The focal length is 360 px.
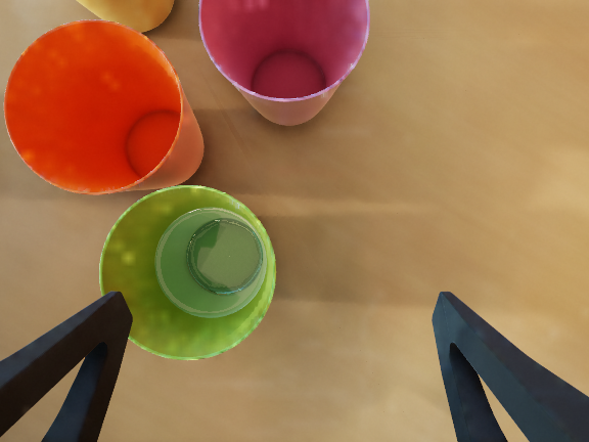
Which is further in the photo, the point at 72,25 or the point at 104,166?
the point at 104,166

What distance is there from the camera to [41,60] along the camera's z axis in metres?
0.165

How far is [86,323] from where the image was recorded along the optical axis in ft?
0.314

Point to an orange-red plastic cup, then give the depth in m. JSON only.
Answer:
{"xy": [123, 132], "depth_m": 0.234}

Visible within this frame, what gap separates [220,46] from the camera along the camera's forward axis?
18.1cm

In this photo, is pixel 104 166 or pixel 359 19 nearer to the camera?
pixel 359 19

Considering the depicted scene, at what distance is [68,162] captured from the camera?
18.2cm

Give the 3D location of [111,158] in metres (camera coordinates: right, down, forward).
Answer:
(-0.112, -0.038, 0.223)

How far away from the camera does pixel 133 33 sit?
0.159 meters

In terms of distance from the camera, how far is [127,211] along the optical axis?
15.7 cm

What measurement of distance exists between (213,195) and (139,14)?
0.442 feet

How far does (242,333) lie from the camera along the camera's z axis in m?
0.161

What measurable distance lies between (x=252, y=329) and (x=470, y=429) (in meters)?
0.092

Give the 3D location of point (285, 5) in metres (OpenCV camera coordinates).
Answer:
(-0.005, -0.121, 0.200)

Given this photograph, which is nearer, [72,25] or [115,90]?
[72,25]

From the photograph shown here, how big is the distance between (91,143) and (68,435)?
0.161 meters

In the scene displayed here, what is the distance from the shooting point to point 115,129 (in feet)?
0.744

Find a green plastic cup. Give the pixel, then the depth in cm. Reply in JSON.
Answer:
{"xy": [223, 267], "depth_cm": 19.9}

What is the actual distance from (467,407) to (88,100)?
22.3cm
